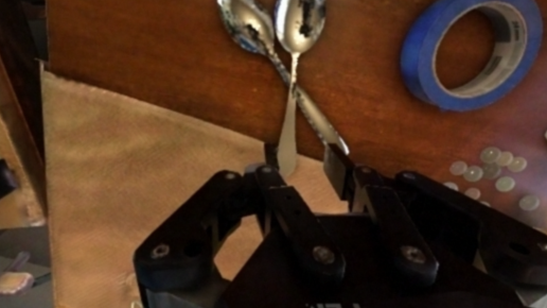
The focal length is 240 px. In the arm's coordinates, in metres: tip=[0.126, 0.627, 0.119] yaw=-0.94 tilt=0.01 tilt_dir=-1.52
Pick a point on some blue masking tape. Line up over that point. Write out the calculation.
Blue masking tape: pixel (515, 10)
Going straight down, the gripper lands at: (281, 116)
Gap right in the picture ≈ 0.188 m
Gap up in the picture ≈ 0.103 m
Picture right, in the arm's axes = (cos(yaw), sin(yaw)) = (cos(-0.94), sin(-0.94)) = (0.590, -0.808)
Picture up, in the arm's axes = (-sin(yaw), cos(yaw)) = (0.808, 0.590)
Move = gap right × picture right + gap up × picture up = 0.188 × (0.590, -0.808) + 0.103 × (0.808, 0.590) = (0.194, -0.091) m
Goal = tip + move = (0.126, 0.627) + (0.194, -0.091) = (0.320, 0.536) m
Distance to move = √(0.194² + (-0.091)²) = 0.214 m
Lined up already (within 0.02 m)? 0.214 ≥ 0.02, so no
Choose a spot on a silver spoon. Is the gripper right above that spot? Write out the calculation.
Silver spoon: pixel (259, 35)
Going straight down, the gripper lands at: (281, 116)
Gap right in the picture ≈ -0.026 m
Gap up in the picture ≈ 0.080 m
Picture right, in the arm's axes = (cos(yaw), sin(yaw)) = (cos(-0.94), sin(-0.94)) = (0.590, -0.808)
Picture up, in the arm's axes = (-sin(yaw), cos(yaw)) = (0.808, 0.590)
Move = gap right × picture right + gap up × picture up = -0.026 × (0.590, -0.808) + 0.080 × (0.808, 0.590) = (0.049, 0.068) m
Goal = tip + move = (0.126, 0.627) + (0.049, 0.068) = (0.175, 0.695) m
Distance to move = √(0.049² + 0.068²) = 0.084 m
Lined up (within 0.02 m)? 0.084 ≥ 0.02, so no
